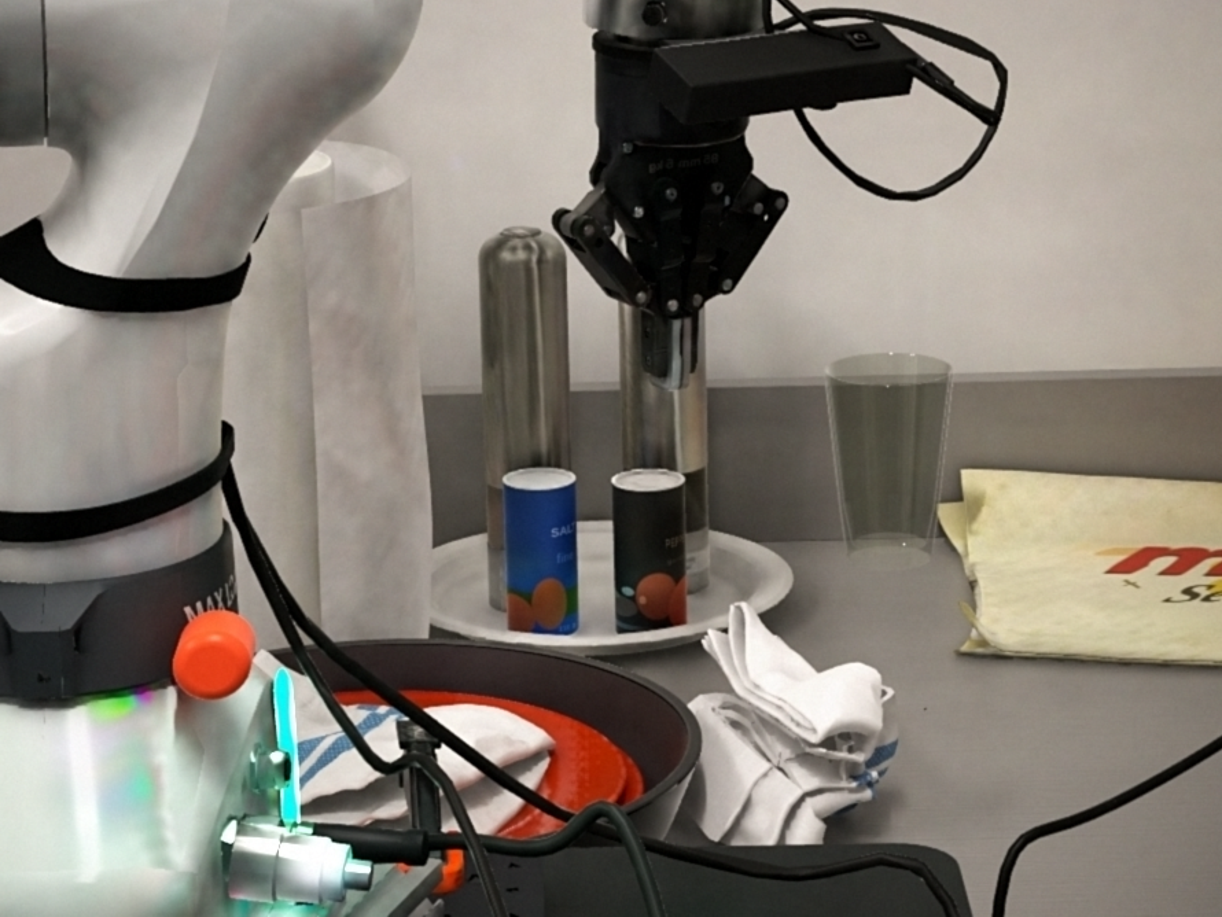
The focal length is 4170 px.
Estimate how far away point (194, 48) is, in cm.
134.9
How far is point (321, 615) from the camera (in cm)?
221.4
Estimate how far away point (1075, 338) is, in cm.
251.4
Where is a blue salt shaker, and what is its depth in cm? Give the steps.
Position in the image: (549, 563)
Endpoints: (505, 552), (577, 551)
Size in pixels = sqrt((577 - 505)**2 + (552 - 551)**2) = 72 px
Real size ~ 4.1 cm
Distance from the camera = focal length * real size / size in pixels = 4170 * 4.1 / 72 = 237.5 cm
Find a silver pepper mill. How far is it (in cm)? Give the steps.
Position in the image: (514, 293)
Endpoints: (483, 420), (571, 418)
Size in pixels = sqrt((571 - 483)**2 + (420 - 418)**2) = 88 px
Real size ~ 5.0 cm
Distance from the camera = focal length * real size / size in pixels = 4170 * 5.0 / 88 = 236.9 cm
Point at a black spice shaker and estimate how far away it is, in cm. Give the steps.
Position in the image: (637, 608)
Endpoints: (613, 552), (686, 550)
Size in pixels = sqrt((686 - 613)**2 + (552 - 550)**2) = 73 px
Real size ~ 4.1 cm
Distance from the camera = focal length * real size / size in pixels = 4170 * 4.1 / 73 = 234.2 cm
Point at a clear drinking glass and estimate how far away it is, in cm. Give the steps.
Position in the image: (895, 482)
Endpoints: (889, 353), (889, 570)
Size in pixels = 570 - 353 = 217 px
Real size ~ 13.2 cm
Distance from the camera = focal length * real size / size in pixels = 4170 * 13.2 / 217 = 253.7 cm
